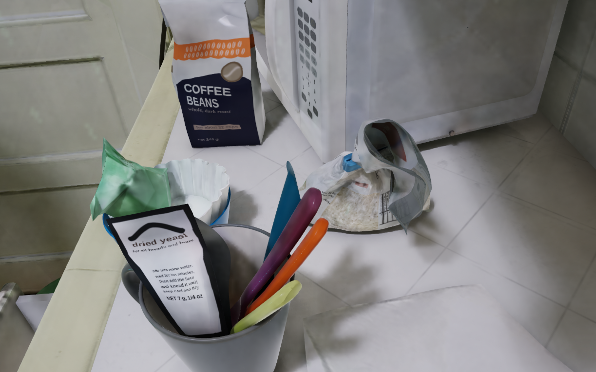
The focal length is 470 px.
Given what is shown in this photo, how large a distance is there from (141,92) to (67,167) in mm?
431

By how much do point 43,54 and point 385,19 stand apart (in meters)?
0.961

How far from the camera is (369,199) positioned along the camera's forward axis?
431mm

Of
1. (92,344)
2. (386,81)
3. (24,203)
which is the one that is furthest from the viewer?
(24,203)

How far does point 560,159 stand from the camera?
548 mm

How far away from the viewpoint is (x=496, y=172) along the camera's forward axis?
53.5cm

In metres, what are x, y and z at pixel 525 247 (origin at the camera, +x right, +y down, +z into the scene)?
(0.213, 0.057, 0.442)

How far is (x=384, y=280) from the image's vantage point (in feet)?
1.377

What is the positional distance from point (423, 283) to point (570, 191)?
0.215 metres

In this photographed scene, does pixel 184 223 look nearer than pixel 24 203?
Yes

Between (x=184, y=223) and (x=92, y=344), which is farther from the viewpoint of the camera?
(x=92, y=344)

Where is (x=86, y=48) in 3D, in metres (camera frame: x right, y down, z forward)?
(-0.498, -0.323, 1.101)

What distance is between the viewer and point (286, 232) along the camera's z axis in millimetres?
298

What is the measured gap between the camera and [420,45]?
476 millimetres

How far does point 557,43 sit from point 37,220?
1.430 metres

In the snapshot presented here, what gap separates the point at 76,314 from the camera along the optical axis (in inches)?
15.82

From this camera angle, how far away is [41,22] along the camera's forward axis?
1.062 metres
